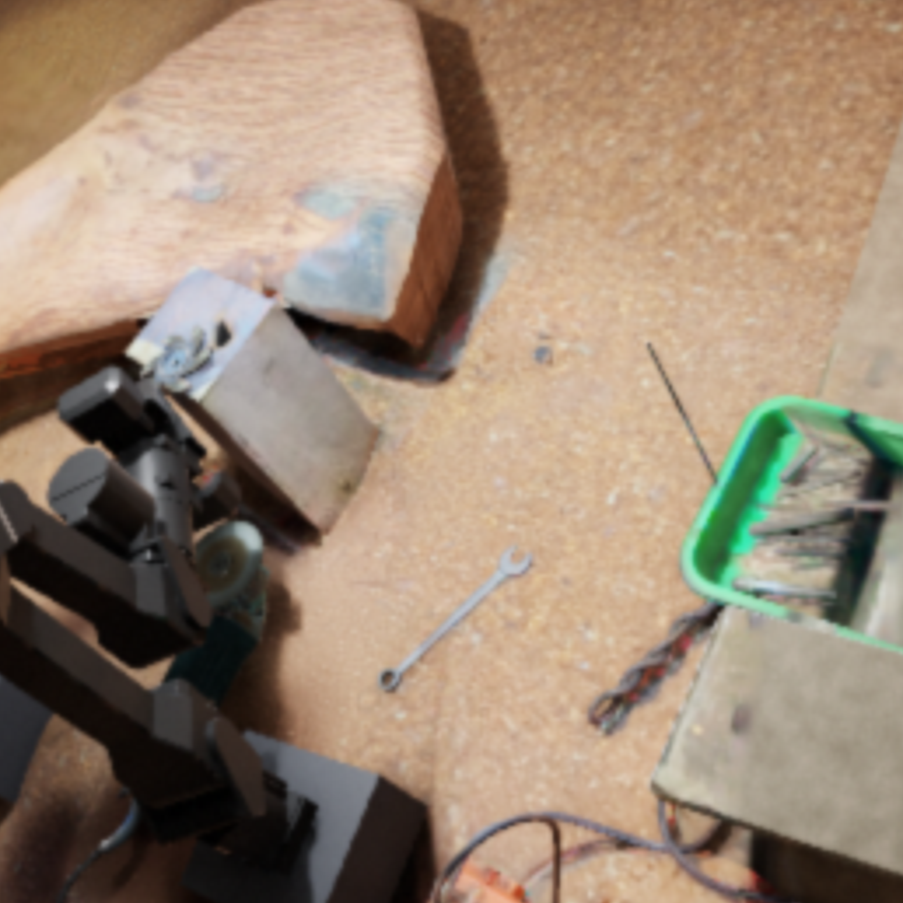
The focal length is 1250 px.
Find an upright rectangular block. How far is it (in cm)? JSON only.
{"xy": [257, 411], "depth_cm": 106.8}
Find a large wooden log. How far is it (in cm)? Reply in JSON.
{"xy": [327, 197], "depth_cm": 114.4}
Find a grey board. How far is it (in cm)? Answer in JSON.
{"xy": [834, 782], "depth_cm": 78.7}
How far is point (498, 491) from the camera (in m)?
1.127
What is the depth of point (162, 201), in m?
1.280
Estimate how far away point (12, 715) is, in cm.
118.6
